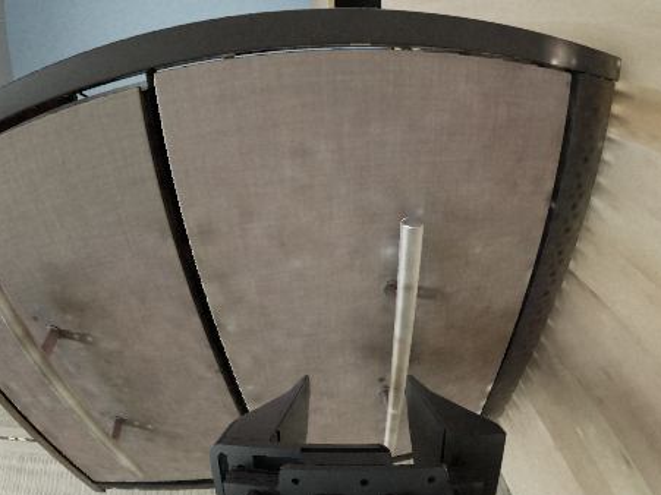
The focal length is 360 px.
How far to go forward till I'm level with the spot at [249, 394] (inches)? 1.5 inches
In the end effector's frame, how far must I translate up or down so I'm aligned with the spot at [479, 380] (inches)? Down 1.2 inches
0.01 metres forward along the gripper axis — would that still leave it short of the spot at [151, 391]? Yes
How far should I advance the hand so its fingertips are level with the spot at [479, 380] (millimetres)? 89 millimetres
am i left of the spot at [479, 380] Yes
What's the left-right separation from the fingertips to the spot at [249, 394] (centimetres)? Left 7.1 centimetres
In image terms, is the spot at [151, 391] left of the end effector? Yes
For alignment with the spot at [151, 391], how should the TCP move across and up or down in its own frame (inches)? Left 5.5 inches; down 0.8 inches
